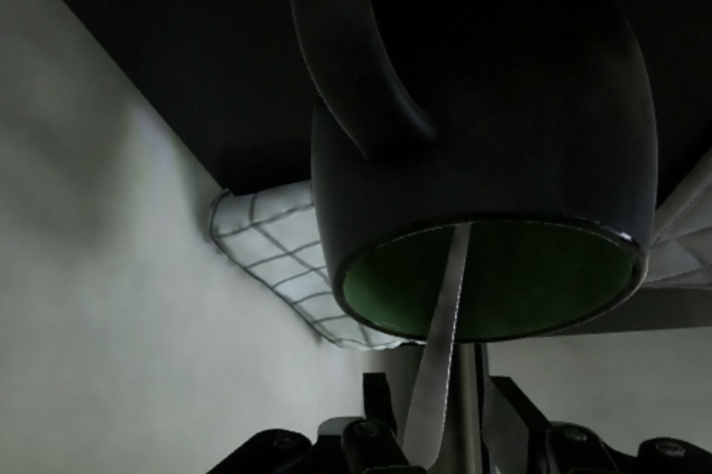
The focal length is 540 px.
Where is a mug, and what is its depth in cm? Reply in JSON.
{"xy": [475, 114], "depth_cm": 12.3}
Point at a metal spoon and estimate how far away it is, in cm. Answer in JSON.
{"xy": [437, 354], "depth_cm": 19.2}
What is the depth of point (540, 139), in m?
0.121
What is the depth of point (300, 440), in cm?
11.6
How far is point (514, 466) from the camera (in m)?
0.138
